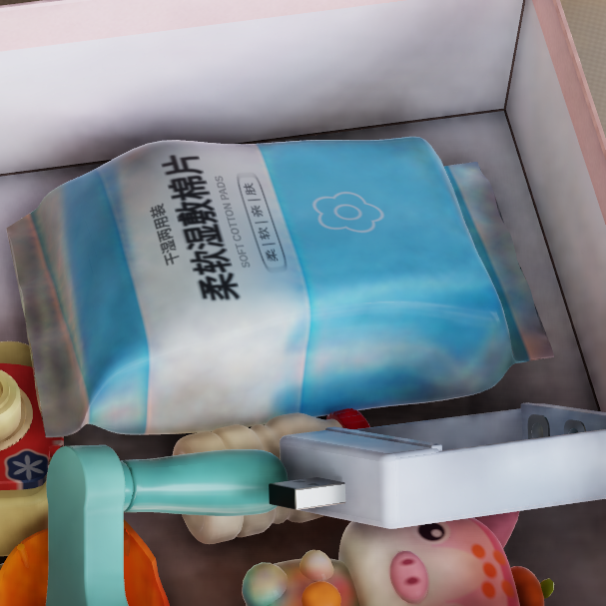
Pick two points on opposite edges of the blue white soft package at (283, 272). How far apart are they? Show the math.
Physical size: about 12.3 cm
Opposite edges: (23, 308), (513, 242)
Size in the image = sqrt((513 - 23)^2 + (308 - 242)^2) = 494 px
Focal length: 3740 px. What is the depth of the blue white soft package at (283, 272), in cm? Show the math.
Depth = focal length * physical size / size in the image = 3740 * 12.3 / 494 = 93.1 cm
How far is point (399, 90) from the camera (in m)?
0.959
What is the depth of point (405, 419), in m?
0.917
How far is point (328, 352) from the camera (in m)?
0.885
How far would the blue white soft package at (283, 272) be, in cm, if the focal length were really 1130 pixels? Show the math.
Depth = focal length * physical size / size in the image = 1130 * 12.3 / 494 = 28.1 cm
